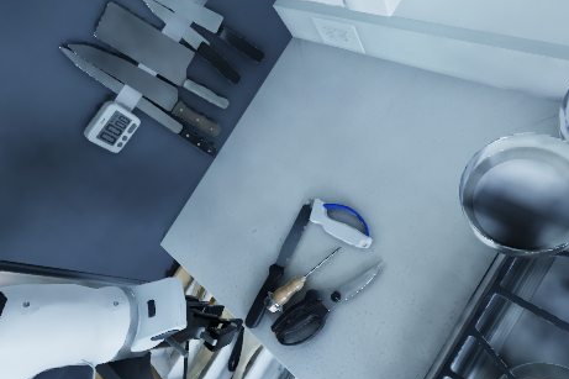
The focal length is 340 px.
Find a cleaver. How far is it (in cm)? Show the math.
Position in the image: (167, 63)
Edge pixels: (157, 72), (176, 40)
Size in the image = √((176 − 157)² + (72 − 40)²) = 37 px
True size ≈ 7.1 cm
Distance = focal length × true size / size in the image = 340 × 7.1 / 37 = 65.2 cm
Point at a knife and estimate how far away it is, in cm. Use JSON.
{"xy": [149, 85], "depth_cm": 65.5}
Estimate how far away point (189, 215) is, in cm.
83.8
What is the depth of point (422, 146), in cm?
63.3
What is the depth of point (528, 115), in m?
0.569
